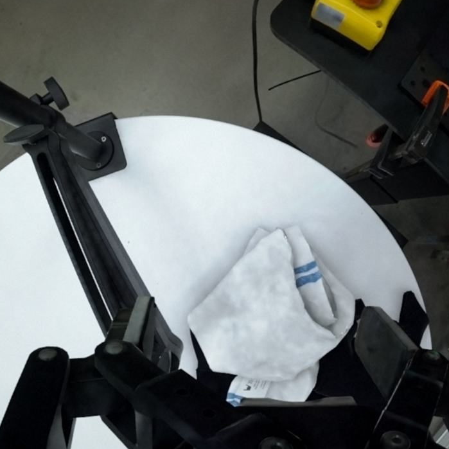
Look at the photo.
Along the gripper's pointing direction, the yellow emergency stop box at column 367, row 25 lies ahead of the fingertips by 22.6 cm.
In the pointing direction, the distance still to close between the jaws and pixel column 70, row 209 is 15.1 cm.
The in-plane displacement between the gripper axis and the yellow emergency stop box at column 367, row 25 amounts to 14.3 cm to the right and 18.6 cm up.
The approach-axis offset between the TCP and the white cloth at column 286, row 297 is 27.9 cm.
Ignoring sideways offset, pixel column 272, row 297 is ahead of the fingertips along the gripper's pointing direction by 29.0 cm.
